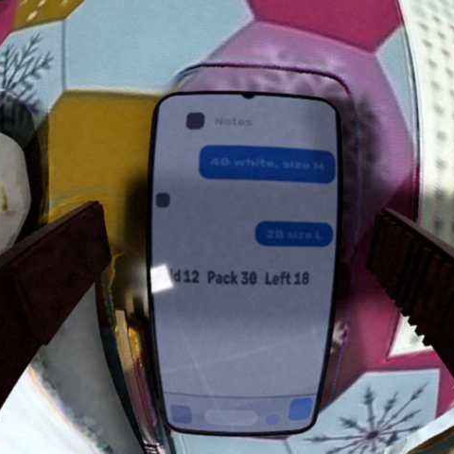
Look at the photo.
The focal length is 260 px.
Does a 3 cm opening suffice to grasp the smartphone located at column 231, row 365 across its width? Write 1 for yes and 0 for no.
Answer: 0
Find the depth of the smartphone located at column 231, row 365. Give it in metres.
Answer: 0.091
